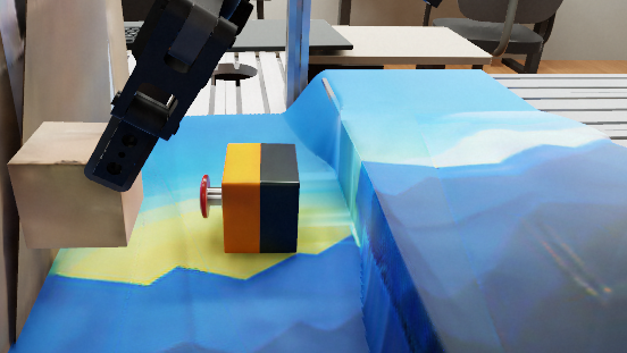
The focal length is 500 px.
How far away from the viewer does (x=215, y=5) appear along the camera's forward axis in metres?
0.180

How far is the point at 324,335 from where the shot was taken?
1.209ft

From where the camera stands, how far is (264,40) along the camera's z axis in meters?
1.027

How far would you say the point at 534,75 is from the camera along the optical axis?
2.418 ft

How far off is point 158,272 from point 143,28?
0.260 meters

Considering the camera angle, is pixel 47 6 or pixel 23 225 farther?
pixel 47 6

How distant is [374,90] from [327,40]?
46.2 cm

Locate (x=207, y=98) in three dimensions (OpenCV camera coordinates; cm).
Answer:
(-16.2, -12.0, 76.5)

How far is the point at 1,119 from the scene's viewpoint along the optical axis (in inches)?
12.68

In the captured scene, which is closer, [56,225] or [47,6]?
[56,225]

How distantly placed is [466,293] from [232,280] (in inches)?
7.45

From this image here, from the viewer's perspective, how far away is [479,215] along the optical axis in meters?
0.376

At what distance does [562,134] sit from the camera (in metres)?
0.488

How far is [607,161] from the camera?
1.440ft

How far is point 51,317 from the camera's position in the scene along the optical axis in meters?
0.370

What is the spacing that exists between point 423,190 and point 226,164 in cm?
16.6

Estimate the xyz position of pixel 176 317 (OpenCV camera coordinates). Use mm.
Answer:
(-101, 103, 376)

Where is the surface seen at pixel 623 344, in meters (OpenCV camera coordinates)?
(0.162, 0.088, 0.268)

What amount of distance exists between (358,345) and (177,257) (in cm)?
17.3

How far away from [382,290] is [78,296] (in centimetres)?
23.0
